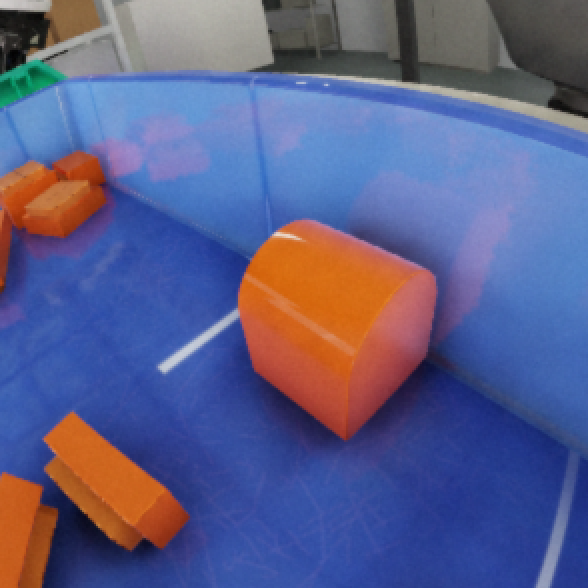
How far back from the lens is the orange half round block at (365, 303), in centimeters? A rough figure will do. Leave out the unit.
8
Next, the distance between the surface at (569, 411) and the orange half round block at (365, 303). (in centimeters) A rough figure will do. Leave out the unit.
5
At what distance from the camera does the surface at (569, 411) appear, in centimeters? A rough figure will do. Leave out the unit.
8
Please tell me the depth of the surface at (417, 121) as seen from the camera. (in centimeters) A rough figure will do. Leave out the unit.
8
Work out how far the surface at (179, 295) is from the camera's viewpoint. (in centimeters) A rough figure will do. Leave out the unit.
14
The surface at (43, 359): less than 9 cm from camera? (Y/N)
N
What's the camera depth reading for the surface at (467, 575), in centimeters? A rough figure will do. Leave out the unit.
7
